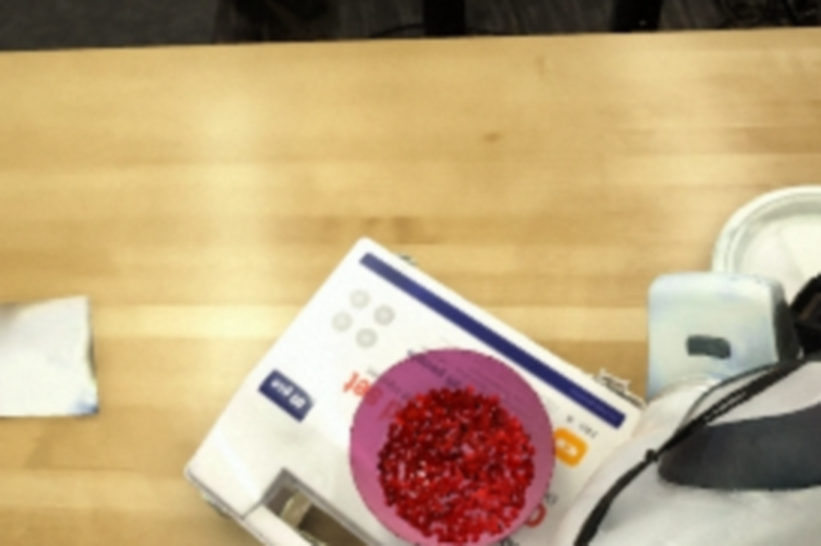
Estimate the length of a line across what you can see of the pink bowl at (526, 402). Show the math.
Physical span ≈ 12.0 cm
Opposite edges: (350, 449), (555, 449)
Apparent span = 555 - 350 = 205 px
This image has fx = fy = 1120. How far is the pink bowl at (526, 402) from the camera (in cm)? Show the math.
Depth = focal length * physical span / apparent span = 1120 * 12.0 / 205 = 65.6 cm
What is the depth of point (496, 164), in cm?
90.2
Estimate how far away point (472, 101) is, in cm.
94.1
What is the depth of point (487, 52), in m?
0.968
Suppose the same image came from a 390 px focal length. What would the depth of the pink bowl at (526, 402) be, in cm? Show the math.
Depth = focal length * physical span / apparent span = 390 * 12.0 / 205 = 22.8 cm
